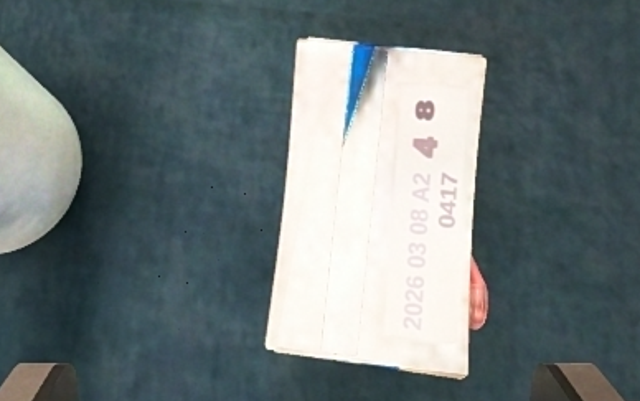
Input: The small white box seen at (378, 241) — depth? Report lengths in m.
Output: 0.140 m
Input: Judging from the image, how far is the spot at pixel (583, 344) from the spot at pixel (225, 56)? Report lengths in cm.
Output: 15.7 cm
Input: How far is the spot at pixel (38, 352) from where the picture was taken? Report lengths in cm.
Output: 24.3 cm
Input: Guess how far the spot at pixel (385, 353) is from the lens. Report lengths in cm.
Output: 13.8 cm
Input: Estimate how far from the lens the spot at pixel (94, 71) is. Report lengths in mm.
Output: 254 mm
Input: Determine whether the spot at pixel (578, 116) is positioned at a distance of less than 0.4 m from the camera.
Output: yes
